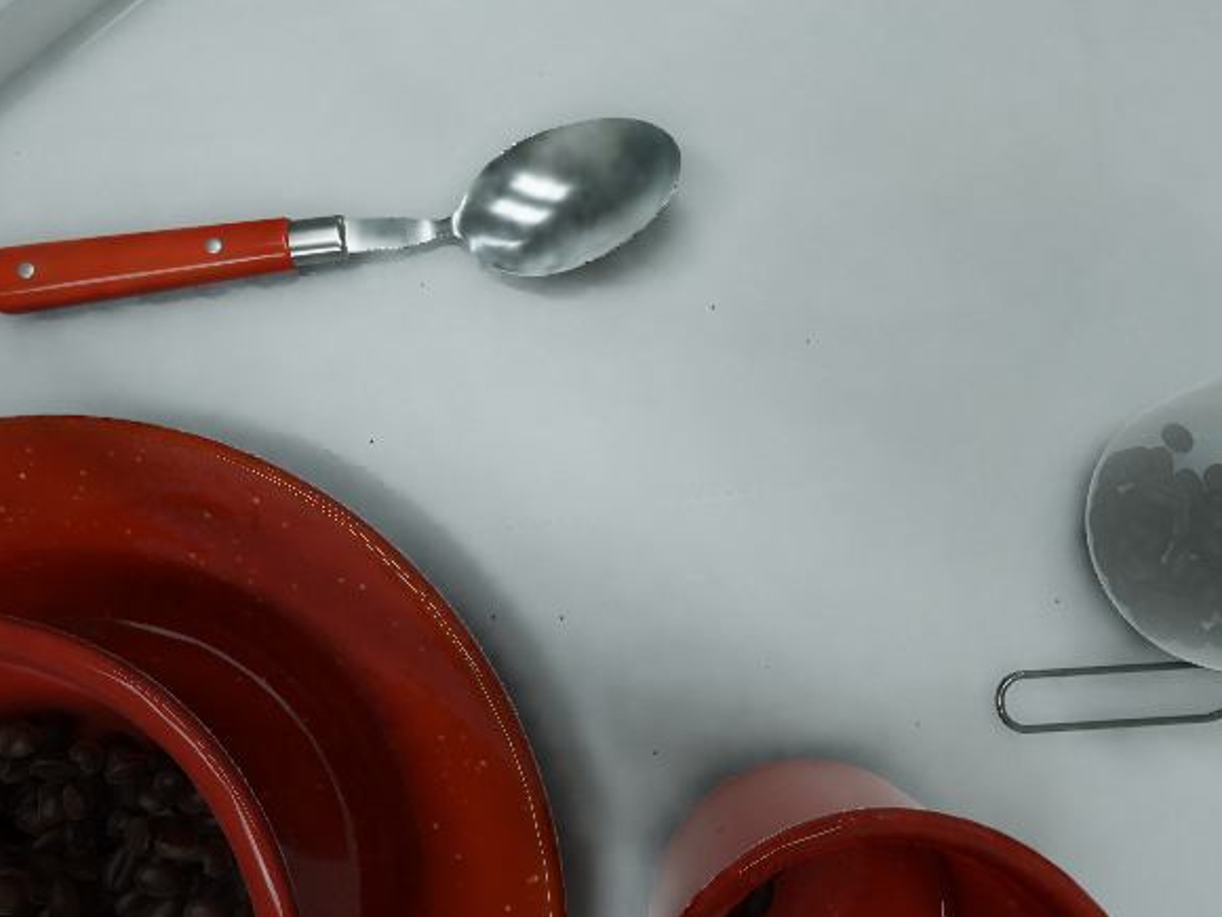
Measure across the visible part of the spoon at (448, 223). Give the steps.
Real span ≈ 18.0 cm
Endpoints: (32, 314), (680, 173)
Span in the image = √((680 - 32)² + (314 - 173)²) = 663 px
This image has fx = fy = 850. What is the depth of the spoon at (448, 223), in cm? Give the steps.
Distance from the camera = focal length × real span / span in the image = 850 × 18.0 / 663 = 23.1 cm
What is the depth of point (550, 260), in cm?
23.2
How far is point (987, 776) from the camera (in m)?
0.222
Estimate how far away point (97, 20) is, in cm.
24.7
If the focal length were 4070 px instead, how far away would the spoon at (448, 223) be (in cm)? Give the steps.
Distance from the camera = focal length × real span / span in the image = 4070 × 18.0 / 663 = 110.5 cm
